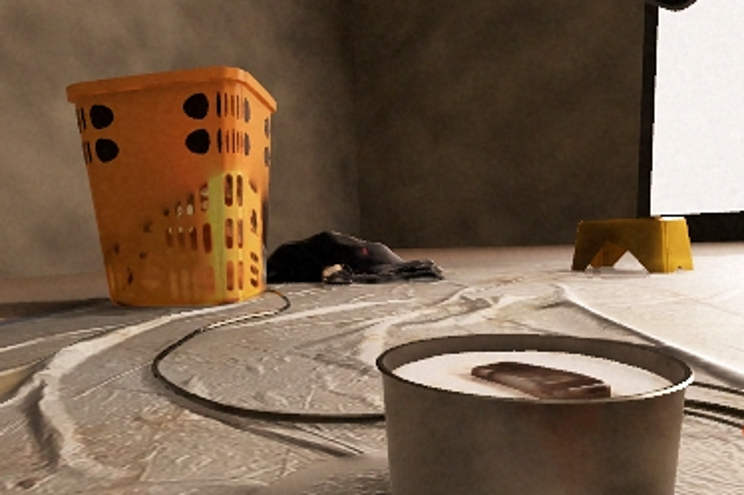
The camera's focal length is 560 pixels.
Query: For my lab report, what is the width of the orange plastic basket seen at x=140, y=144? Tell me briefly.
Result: Something like 363 mm.
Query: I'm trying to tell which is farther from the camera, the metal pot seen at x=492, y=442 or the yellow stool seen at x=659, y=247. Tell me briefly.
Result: The yellow stool is further away.
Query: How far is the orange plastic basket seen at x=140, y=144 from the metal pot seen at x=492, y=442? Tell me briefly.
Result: About 985 mm, straight-line.
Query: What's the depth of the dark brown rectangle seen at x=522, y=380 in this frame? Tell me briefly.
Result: The depth is 226 mm.
